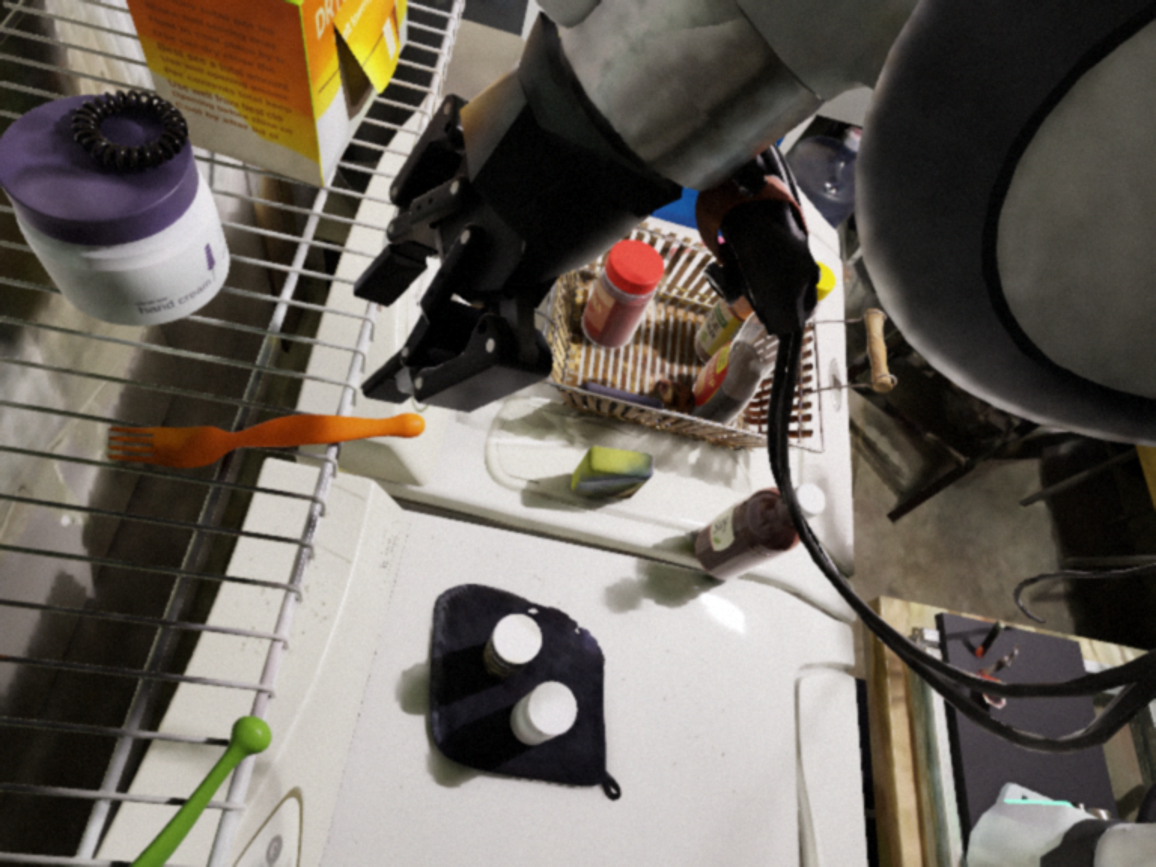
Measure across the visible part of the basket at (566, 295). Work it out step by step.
Actual span ≈ 24.2 cm
Edges: (639, 424), (687, 236)
Span in the image = sqrt((687 - 639)^2 + (424 - 236)^2) = 194 px
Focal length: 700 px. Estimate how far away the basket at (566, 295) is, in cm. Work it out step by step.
Distance = focal length * actual span / span in the image = 700 * 24.2 / 194 = 87.3 cm
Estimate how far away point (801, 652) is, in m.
0.77
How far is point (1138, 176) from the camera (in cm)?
9.7
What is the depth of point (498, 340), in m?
0.25
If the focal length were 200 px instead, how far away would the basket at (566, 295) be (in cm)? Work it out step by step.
Distance = focal length * actual span / span in the image = 200 * 24.2 / 194 = 24.9 cm
